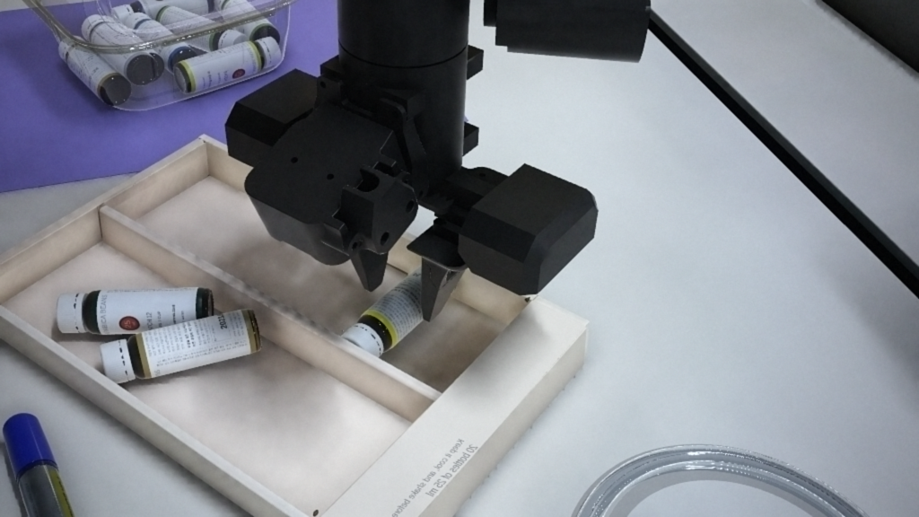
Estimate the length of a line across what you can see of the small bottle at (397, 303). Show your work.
True size: about 2.3 cm
Endpoints: (387, 292), (417, 325)
Size in the image = sqrt((417 - 387)^2 + (325 - 292)^2) = 45 px
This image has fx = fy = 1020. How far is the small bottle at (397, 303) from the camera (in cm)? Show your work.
Distance = focal length * true size / size in the image = 1020 * 2.3 / 45 = 52.1 cm
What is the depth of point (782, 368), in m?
0.55
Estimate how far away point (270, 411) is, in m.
0.51
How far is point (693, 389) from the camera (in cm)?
53.0
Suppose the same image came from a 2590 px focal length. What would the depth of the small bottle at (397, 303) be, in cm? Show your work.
Distance = focal length * true size / size in the image = 2590 * 2.3 / 45 = 132.4 cm
